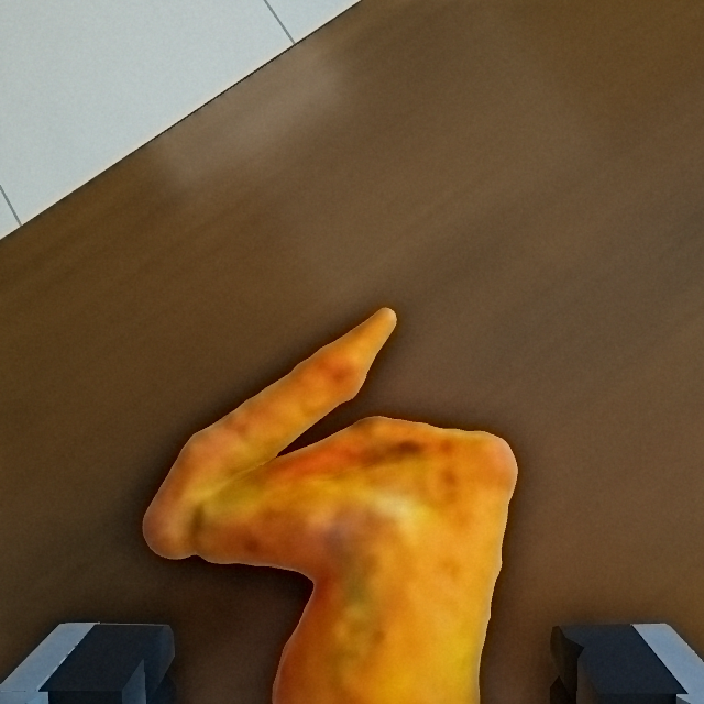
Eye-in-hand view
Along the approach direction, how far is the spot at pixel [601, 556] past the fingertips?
The fingertips would draw even with the spot at pixel [601, 556] after a forward move of 0.013 m.

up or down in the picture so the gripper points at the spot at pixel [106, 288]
In the wrist camera image, pointing straight at the spot at pixel [106, 288] requires the gripper to move up.

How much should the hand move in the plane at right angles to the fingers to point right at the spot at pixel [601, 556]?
The planar move that aligns the end effector with the spot at pixel [601, 556] is 0.038 m to the right and 0.011 m up.

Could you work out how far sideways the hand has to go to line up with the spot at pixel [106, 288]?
Relative to the jaws, the side-to-side position of the spot at pixel [106, 288] is 0.046 m to the left.

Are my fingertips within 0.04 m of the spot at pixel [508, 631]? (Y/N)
Y.

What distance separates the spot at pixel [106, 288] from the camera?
The depth of the spot at pixel [106, 288] is 0.109 m.

